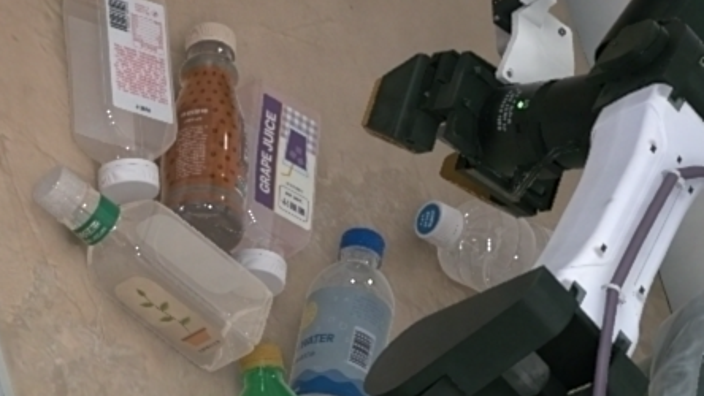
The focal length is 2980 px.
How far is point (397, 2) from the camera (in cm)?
228.9
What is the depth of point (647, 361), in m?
1.964
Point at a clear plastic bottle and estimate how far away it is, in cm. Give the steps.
Location: (116, 18)
Edges: (68, 77), (170, 70)
Size in the image = √((170 − 68)² + (77 − 70)²) = 102 px
Physical size ≈ 7.1 cm
Distance = focal length × physical size ÷ size in the image = 2980 × 7.1 ÷ 102 = 207.4 cm
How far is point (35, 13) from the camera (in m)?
2.028
